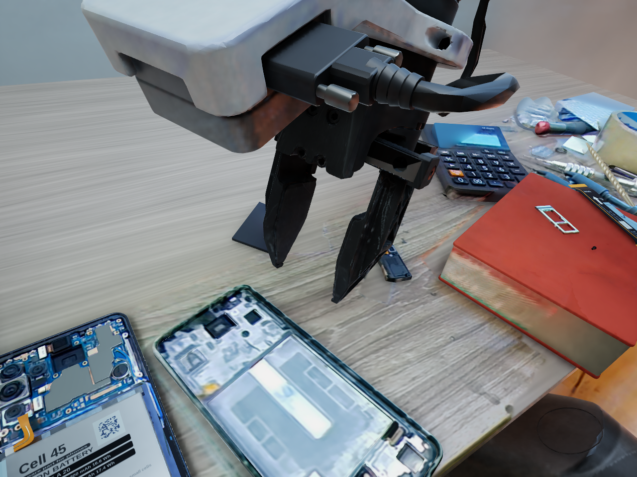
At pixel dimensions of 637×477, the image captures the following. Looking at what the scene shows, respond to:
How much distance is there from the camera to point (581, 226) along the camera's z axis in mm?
300

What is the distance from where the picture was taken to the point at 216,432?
0.190 m

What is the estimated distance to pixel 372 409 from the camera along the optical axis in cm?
20.7

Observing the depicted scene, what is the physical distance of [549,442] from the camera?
29.3cm

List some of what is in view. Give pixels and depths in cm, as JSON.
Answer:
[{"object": "red rectangular block", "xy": [502, 276], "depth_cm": 25.4}, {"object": "beige twisted rod", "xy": [616, 183], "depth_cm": 41.8}, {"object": "dark red-ended cylinder", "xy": [547, 127], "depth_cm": 52.1}]

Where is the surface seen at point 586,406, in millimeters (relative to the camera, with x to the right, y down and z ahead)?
(218, 137, 305)

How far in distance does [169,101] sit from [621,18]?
1.600 meters

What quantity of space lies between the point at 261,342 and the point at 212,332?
32 mm

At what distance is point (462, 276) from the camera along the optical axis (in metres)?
0.277

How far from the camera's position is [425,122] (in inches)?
6.23

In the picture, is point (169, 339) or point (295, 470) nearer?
point (295, 470)

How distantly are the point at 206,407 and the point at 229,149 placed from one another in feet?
0.513

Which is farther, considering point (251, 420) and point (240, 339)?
point (240, 339)

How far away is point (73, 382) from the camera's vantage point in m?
0.198

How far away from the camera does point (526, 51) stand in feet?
3.368

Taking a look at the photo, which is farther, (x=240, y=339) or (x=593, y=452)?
(x=593, y=452)

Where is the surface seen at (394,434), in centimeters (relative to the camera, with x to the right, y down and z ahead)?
(4.0, 10.2, 19.6)

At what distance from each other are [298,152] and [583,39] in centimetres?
138.8
